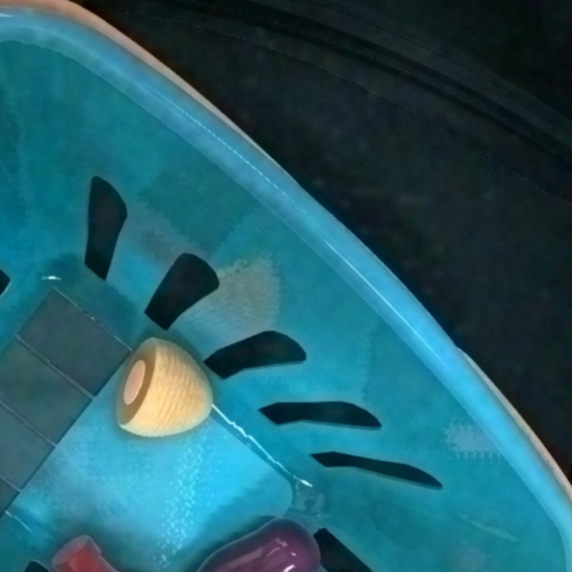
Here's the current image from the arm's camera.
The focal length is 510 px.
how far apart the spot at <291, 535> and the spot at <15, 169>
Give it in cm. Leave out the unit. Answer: 16.6
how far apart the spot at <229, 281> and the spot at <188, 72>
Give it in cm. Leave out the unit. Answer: 13.9
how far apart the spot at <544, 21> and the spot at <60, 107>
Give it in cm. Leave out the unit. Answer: 35.1
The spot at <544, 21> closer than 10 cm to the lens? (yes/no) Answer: No
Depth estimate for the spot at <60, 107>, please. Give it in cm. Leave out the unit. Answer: 10.5
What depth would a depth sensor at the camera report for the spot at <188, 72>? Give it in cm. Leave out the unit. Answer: 22.5
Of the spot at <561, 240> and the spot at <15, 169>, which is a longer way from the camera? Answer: spot at <561, 240>
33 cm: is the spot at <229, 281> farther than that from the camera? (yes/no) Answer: No
